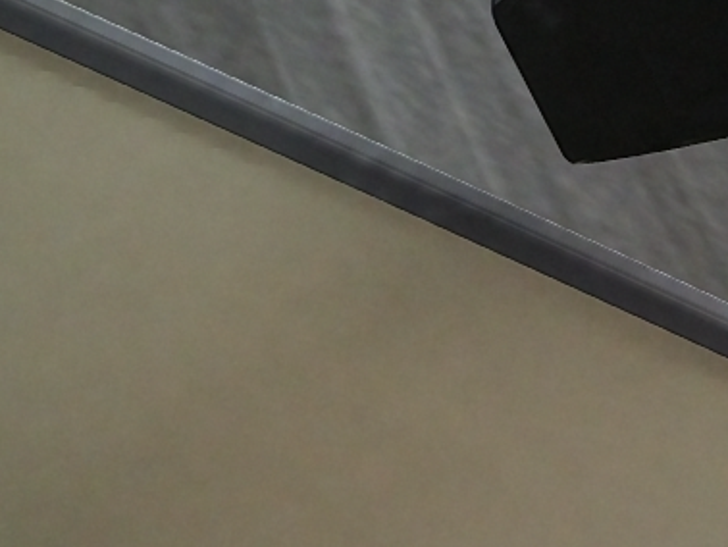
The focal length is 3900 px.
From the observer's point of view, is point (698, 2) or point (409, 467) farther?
point (409, 467)

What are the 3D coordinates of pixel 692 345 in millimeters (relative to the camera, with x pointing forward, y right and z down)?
(505, 43, 9)

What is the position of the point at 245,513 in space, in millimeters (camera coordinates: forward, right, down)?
(520, -16, 32)

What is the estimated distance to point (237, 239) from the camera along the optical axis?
50.5cm

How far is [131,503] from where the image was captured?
52.1 cm

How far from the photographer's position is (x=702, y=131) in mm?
434

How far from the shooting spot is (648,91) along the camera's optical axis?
433mm

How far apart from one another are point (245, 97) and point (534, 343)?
1.96 inches

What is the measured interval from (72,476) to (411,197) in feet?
0.204

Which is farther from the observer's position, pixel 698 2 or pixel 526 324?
pixel 526 324

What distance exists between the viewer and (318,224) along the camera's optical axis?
1.651ft

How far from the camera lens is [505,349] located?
0.507 meters

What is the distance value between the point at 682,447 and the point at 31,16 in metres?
0.102

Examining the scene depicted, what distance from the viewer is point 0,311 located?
0.512m

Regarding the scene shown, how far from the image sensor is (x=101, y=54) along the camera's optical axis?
1.623 ft

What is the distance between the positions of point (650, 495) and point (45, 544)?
82 mm

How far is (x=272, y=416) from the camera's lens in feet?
1.687

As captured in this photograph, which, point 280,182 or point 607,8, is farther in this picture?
point 280,182

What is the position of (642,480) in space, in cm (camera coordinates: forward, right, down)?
(51.3, 3.7, 2.7)

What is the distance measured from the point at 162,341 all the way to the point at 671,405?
0.067 meters
